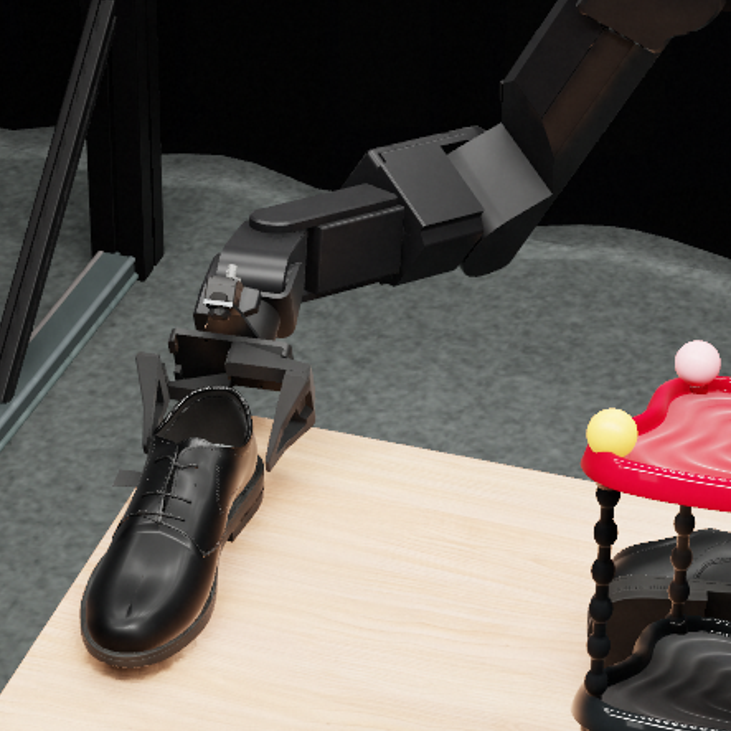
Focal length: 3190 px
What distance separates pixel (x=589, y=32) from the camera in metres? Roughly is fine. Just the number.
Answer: 2.7
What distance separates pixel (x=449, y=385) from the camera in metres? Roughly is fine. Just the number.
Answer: 4.0
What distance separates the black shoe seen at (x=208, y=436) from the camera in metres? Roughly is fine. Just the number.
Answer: 2.6
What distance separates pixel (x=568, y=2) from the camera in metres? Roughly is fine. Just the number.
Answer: 2.7
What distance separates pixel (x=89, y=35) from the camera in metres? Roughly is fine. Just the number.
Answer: 4.0
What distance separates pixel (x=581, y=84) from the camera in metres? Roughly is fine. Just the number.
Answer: 2.7
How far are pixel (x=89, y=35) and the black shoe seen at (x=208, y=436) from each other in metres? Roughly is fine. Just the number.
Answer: 1.4
